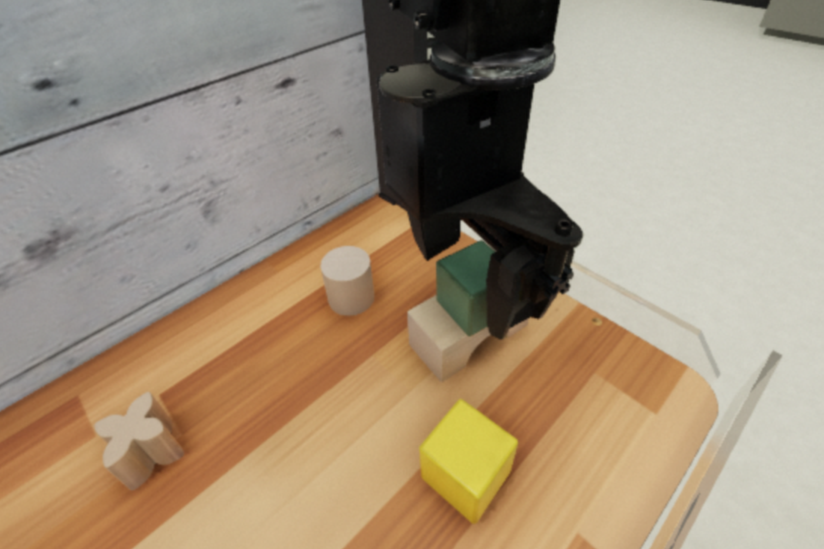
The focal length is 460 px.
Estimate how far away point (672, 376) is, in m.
0.230
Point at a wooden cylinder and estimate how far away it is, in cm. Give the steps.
Position in the image: (340, 285)
Edge pixels: (341, 247), (356, 315)
Size in pixels = sqrt((356 - 341)^2 + (315 - 247)^2) = 70 px
Actual size: about 4.0 cm
Distance = focal length * actual size / size in pixels = 460 * 4.0 / 70 = 26.3 cm
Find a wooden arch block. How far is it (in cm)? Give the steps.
Position in the image: (432, 325)
Edge pixels: (420, 304), (467, 359)
Size in pixels = sqrt((467 - 420)^2 + (359 - 304)^2) = 72 px
Actual size: about 3.6 cm
Distance = focal length * actual size / size in pixels = 460 * 3.6 / 72 = 23.0 cm
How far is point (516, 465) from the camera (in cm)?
20.1
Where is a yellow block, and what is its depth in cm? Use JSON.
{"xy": [479, 456], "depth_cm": 17.5}
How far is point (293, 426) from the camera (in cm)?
21.9
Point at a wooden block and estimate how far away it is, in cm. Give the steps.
Position in the image: (147, 423)
Edge pixels: (104, 463), (170, 419)
Size in pixels = sqrt((170 - 104)^2 + (463 - 419)^2) = 79 px
Actual size: about 3.4 cm
Distance = focal length * actual size / size in pixels = 460 * 3.4 / 79 = 19.8 cm
